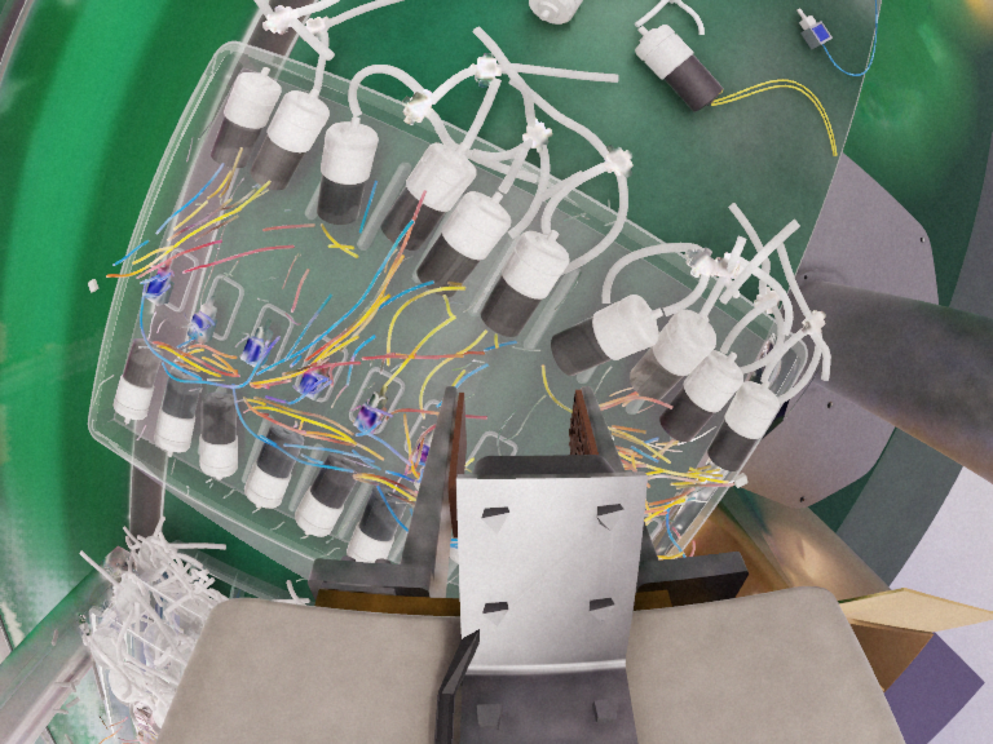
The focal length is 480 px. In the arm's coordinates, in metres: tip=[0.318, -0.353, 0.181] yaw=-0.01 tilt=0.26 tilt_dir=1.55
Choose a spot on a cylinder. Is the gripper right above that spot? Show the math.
Cylinder: pixel (176, 403)
Spot straight below the gripper: (509, 350)
Gap right in the picture ≈ -0.215 m
Gap up in the picture ≈ -0.027 m
Picture right, in the arm's axes = (cos(yaw), sin(yaw)) = (cos(-0.01), sin(-0.01)) = (1.000, -0.010)
Picture up, in the arm's axes = (-sin(yaw), cos(yaw)) = (0.010, 1.000)
Move = gap right × picture right + gap up × picture up = -0.215 × (1.000, -0.010) + (-0.027) × (0.010, 1.000) = (-0.215, -0.025) m
Target = tip + move = (0.318, -0.353) + (-0.215, -0.025) = (0.103, -0.378) m
Distance to move = √((-0.215)² + (-0.025)²) = 0.216 m
Lined up (within 0.02 m)? 0.216 ≥ 0.02, so no
